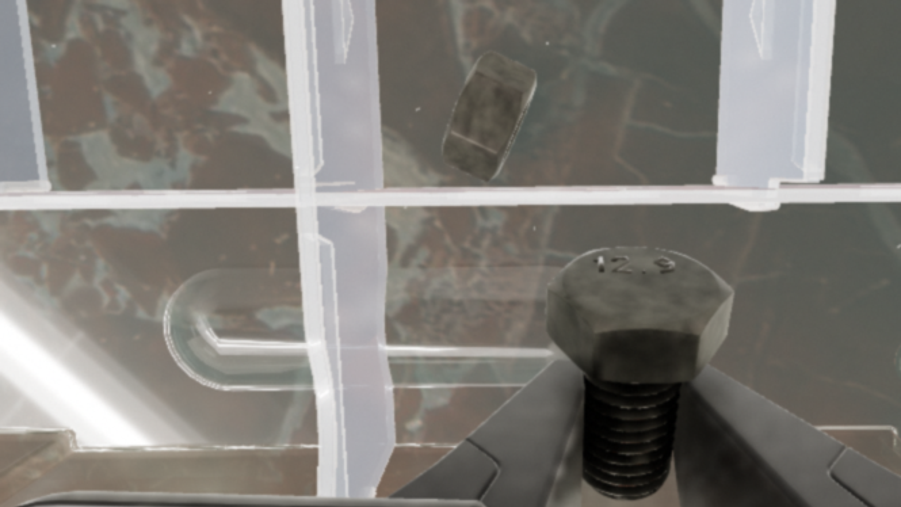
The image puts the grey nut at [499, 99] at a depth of 14.1 centimetres.
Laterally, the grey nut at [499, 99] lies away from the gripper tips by 2.0 centimetres to the left.
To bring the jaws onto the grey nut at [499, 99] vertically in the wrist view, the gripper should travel 3.7 centimetres up.
